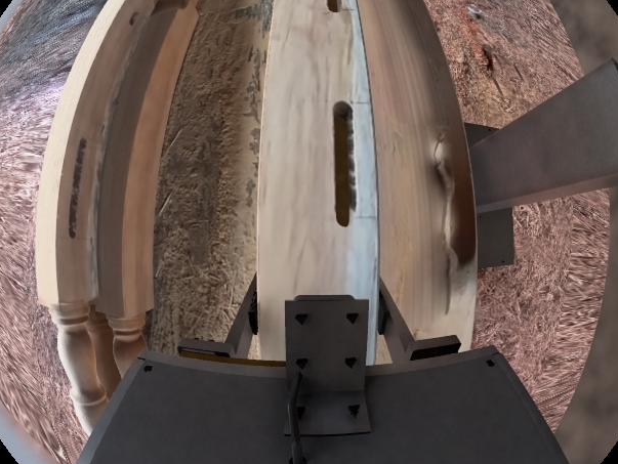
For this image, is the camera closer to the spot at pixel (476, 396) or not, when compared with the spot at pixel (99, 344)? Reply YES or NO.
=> YES
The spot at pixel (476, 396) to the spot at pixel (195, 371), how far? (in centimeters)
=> Roughly 10.9 centimetres
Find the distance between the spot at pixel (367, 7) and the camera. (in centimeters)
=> Roughly 28.4 centimetres
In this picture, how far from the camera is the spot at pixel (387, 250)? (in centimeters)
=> Roughly 26.3 centimetres
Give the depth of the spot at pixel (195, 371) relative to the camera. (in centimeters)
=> Roughly 8.5 centimetres
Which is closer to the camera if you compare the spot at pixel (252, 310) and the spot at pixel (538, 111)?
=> The spot at pixel (252, 310)
